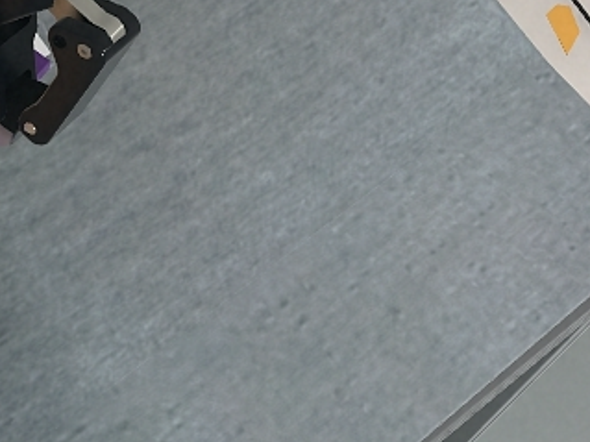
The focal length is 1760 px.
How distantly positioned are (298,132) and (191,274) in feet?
0.345

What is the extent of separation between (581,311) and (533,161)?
0.088 m

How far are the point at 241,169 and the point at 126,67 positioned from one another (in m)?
0.083

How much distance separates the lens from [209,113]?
943 mm

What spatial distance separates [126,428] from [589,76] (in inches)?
18.82

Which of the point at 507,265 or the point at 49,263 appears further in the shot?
the point at 507,265

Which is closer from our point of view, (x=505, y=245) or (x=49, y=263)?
(x=49, y=263)

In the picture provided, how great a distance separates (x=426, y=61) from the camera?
987 mm

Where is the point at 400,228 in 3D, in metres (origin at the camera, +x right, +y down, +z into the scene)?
(0.056, 0.004, 0.939)

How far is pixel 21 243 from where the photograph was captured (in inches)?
34.96

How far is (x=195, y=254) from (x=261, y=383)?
0.077 meters

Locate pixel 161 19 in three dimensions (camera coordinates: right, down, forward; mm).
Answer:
(-72, -110, 961)

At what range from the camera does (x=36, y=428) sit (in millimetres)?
849

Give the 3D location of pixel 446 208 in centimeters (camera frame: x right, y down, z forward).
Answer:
(8.2, -0.7, 95.0)

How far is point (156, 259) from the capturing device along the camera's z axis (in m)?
0.900

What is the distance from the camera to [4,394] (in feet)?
2.798

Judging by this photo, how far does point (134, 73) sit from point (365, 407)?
0.716 feet

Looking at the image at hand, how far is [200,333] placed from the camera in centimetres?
88.8

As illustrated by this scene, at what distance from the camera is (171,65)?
0.950 meters

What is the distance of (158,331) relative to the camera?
0.884 meters
